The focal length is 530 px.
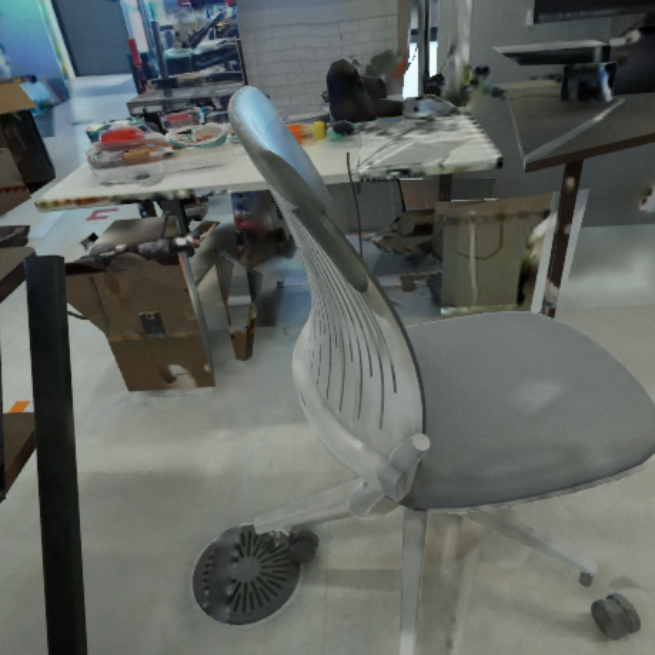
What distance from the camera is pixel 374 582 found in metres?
1.056

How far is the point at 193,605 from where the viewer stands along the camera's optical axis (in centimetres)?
105.1

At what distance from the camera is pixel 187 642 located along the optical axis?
991 millimetres

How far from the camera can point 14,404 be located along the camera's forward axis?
1641 millimetres

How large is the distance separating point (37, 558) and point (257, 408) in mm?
637

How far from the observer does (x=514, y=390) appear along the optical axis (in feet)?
2.595

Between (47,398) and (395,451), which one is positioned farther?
(395,451)

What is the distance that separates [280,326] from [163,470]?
0.683m

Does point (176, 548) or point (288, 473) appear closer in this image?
point (176, 548)

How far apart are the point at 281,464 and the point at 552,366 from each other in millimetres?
750

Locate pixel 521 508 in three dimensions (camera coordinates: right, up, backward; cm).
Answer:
(43.3, -40.7, -116.8)

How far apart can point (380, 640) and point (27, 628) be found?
705mm

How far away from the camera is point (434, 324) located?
976mm

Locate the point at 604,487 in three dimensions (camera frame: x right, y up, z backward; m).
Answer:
(0.631, -0.366, -1.194)

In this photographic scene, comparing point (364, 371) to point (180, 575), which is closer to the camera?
point (364, 371)

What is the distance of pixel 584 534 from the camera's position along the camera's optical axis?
1102 millimetres

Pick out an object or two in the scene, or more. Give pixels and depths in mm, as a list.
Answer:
- light grey chair [461,393]: 796 mm

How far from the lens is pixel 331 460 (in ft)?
4.382
